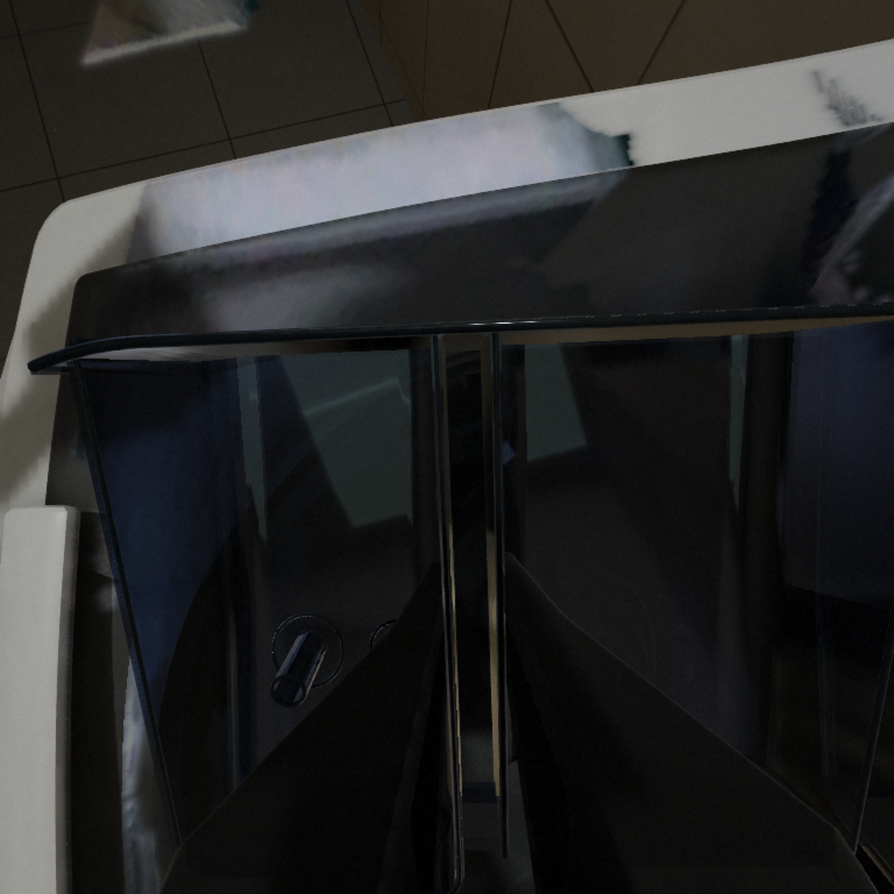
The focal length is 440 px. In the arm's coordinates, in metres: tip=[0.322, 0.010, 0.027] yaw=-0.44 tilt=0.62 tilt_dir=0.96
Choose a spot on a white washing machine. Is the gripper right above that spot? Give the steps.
White washing machine: pixel (505, 148)
Where the gripper would land: (454, 559)
Gap right in the picture ≈ 0.026 m
Gap up in the picture ≈ 0.158 m
Picture right, in the arm's axes = (cos(yaw), sin(yaw)) = (cos(-0.44), sin(-0.44)) = (0.905, -0.426)
Picture up, in the arm's axes = (-sin(yaw), cos(yaw)) = (0.426, 0.905)
Move = gap right * picture right + gap up * picture up = 0.026 * (0.905, -0.426) + 0.158 * (0.426, 0.905) = (0.091, 0.132) m
Goal = tip + move = (0.322, 0.010) + (0.091, 0.132) = (0.413, 0.142) m
Distance to move = sqrt(0.091^2 + 0.132^2) = 0.160 m
Lined up (within 0.02 m)? 0.160 >= 0.02, so no
